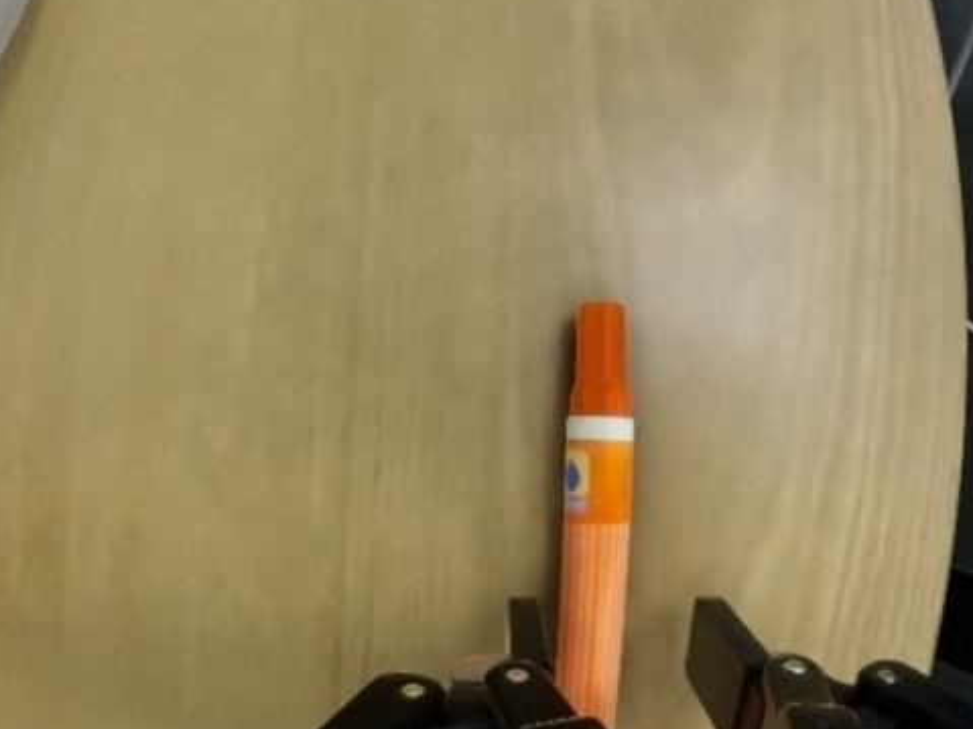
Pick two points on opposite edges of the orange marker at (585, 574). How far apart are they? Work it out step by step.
Real size ≈ 1.5 cm
Edges: (562, 573), (625, 576)
Apparent size = √((625 - 562)² + (576 - 573)²) = 63 px
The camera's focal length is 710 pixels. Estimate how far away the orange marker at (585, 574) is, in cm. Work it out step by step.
Depth = focal length × real size / apparent size = 710 × 1.5 / 63 = 16.9 cm
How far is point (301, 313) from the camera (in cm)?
17.7
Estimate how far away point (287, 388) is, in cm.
17.8
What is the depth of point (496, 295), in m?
0.176
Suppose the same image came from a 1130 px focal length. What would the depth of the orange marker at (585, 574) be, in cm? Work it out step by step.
Depth = focal length × real size / apparent size = 1130 × 1.5 / 63 = 26.9 cm
